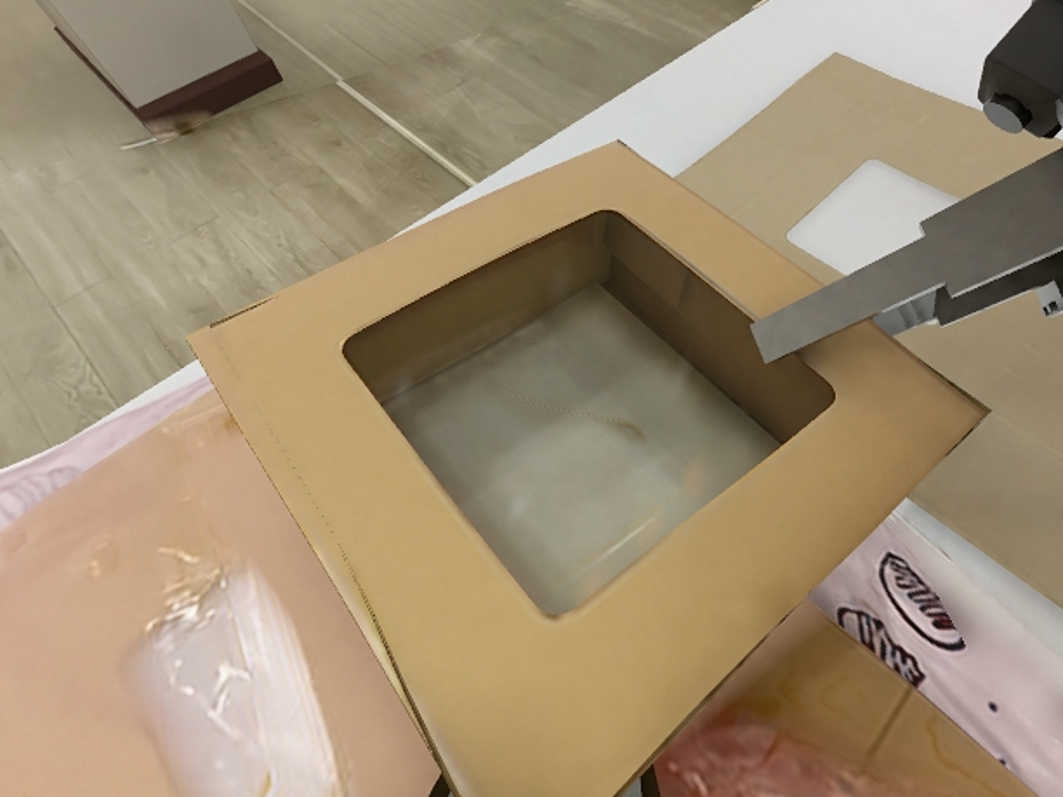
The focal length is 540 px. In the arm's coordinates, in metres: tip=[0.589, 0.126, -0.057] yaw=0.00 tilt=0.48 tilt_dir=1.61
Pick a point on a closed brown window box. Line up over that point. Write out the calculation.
Closed brown window box: at (452, 386)
Going straight down, the gripper lands at: (563, 772)
Offset right in the image ≈ -0.027 m
Offset up in the image ≈ 0.092 m
Image right, in the arm's axes = (cos(yaw), sin(yaw)) = (cos(0.00), sin(0.00)) = (1.000, 0.000)
Image up, in the arm's axes = (-sin(yaw), cos(yaw)) = (0.000, 1.000)
Move = offset right × image right + offset up × image up = -0.027 × (1.000, 0.000) + 0.092 × (0.000, 1.000) = (-0.027, 0.092) m
Target = tip + move = (0.589, 0.126) + (-0.027, 0.092) = (0.562, 0.218) m
Length of the move = √((-0.027)² + 0.092²) = 0.096 m
Lined up before moving (within 0.02 m)? 0.096 ≥ 0.02, so no
